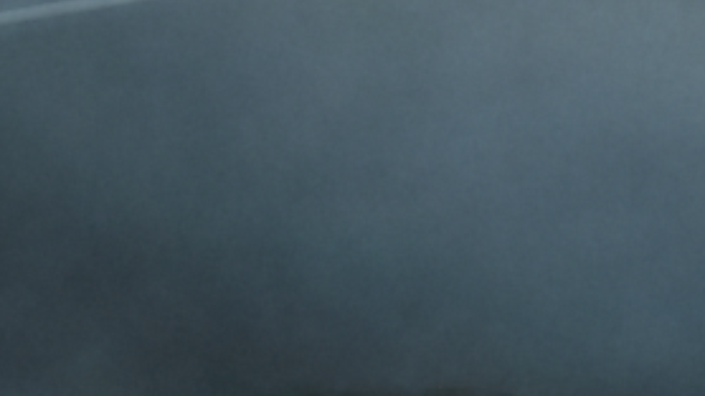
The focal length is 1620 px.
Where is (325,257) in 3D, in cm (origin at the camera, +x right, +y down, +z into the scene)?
(-0.2, 0.5, 13.4)

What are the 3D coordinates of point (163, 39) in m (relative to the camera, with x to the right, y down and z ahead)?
(-0.015, -0.012, 0.128)

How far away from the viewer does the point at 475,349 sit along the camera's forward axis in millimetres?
137

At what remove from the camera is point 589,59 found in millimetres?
130

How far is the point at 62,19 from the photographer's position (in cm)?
12.8

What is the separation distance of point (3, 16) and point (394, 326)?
41 mm

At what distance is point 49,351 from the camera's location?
13.6 cm

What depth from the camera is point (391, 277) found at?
13.5 cm

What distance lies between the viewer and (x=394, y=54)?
12.9 cm

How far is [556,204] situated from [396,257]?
0.046 feet

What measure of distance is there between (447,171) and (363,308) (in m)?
0.014

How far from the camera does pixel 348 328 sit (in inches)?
5.36

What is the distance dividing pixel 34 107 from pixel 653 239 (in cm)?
5.2

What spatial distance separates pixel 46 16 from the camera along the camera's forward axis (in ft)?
0.418

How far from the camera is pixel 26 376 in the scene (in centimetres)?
13.7

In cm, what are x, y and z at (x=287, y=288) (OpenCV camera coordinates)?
(-0.5, 0.7, 13.5)
